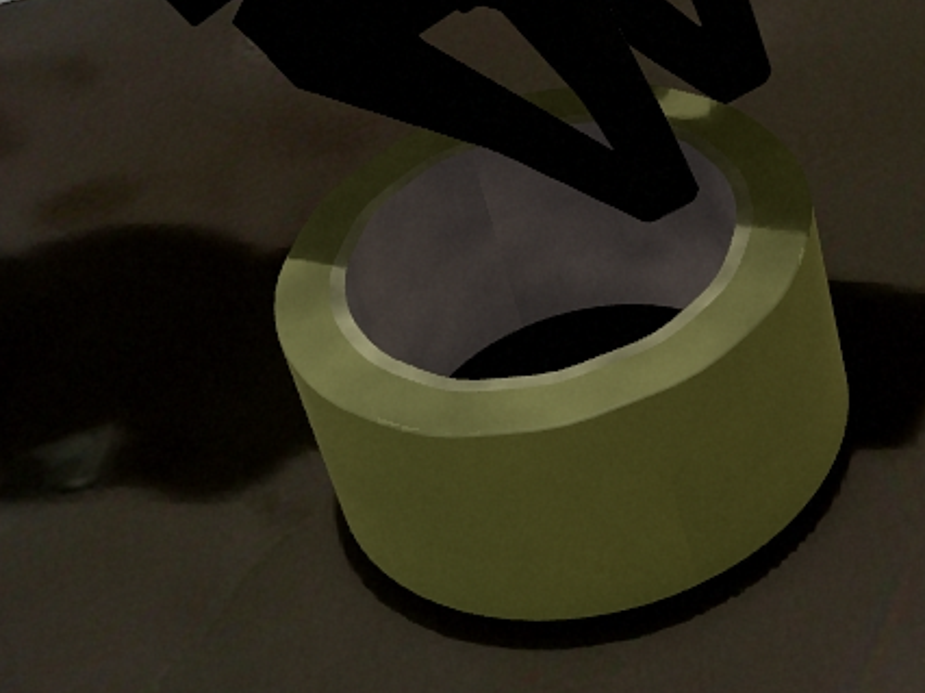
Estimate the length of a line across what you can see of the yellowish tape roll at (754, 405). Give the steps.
True size ≈ 9.7 cm
Opposite edges: (306, 412), (833, 308)
Apparent size = √((833 − 306)² + (412 − 308)²) = 537 px
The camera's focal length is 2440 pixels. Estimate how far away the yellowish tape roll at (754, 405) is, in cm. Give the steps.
Depth = focal length × true size / apparent size = 2440 × 9.7 / 537 = 44.1 cm
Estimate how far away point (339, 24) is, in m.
0.446
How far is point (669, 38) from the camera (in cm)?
49.6
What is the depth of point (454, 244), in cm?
49.2
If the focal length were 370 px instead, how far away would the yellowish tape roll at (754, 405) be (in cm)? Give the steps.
Depth = focal length × true size / apparent size = 370 × 9.7 / 537 = 6.7 cm
